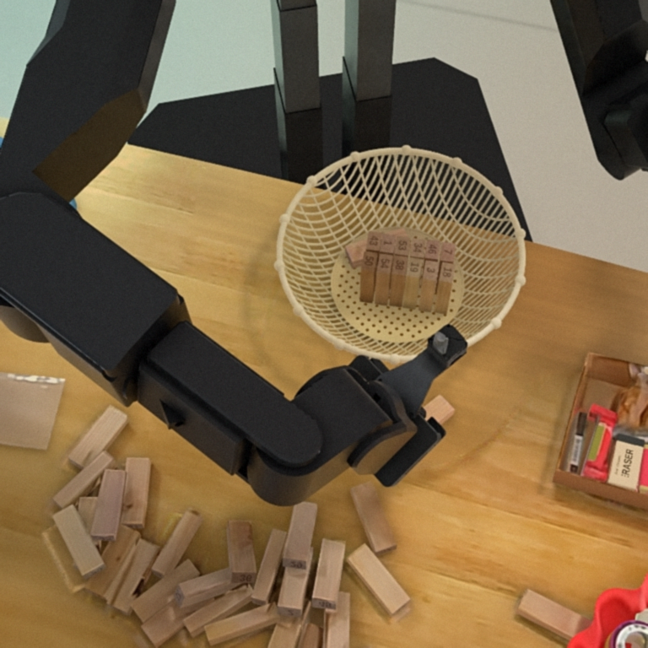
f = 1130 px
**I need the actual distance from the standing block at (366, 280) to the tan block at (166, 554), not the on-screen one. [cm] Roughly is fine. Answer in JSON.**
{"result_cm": 33}

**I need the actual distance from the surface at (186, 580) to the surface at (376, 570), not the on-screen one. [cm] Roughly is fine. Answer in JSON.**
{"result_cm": 17}

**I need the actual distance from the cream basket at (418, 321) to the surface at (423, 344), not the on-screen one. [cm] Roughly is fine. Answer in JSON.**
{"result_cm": 3}

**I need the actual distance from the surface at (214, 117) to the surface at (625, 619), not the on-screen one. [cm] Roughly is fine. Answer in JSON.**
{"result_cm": 118}

